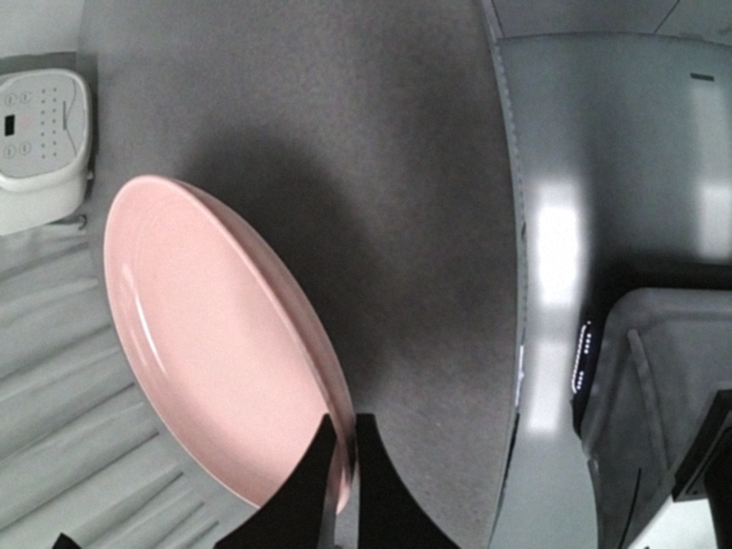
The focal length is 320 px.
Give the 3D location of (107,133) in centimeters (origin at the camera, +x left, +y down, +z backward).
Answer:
(30.7, -16.7, -26.8)

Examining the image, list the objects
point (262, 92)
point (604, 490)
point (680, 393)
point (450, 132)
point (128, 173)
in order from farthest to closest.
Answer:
1. point (604, 490)
2. point (680, 393)
3. point (128, 173)
4. point (262, 92)
5. point (450, 132)

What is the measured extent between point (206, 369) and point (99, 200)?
34.9 cm

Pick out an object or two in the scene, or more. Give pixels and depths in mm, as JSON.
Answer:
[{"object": "pink plate", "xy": [255, 369], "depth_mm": 144}]

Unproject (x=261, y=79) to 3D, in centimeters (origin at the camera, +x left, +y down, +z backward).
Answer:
(5.4, -10.1, -14.0)

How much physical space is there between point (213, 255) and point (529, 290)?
942 mm

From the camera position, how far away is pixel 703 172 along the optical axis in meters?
0.502

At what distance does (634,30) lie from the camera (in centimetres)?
40.7

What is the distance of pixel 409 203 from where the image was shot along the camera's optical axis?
0.404ft

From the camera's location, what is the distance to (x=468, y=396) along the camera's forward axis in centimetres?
13.5

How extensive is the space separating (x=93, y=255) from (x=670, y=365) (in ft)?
3.297

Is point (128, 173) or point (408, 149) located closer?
point (408, 149)

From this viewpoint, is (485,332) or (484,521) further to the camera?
(484,521)

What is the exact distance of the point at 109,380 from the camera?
451mm

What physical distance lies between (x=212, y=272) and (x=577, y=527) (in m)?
1.882

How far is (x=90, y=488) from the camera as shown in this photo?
1.187 ft

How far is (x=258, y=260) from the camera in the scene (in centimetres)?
8.8

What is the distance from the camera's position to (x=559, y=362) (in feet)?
2.919
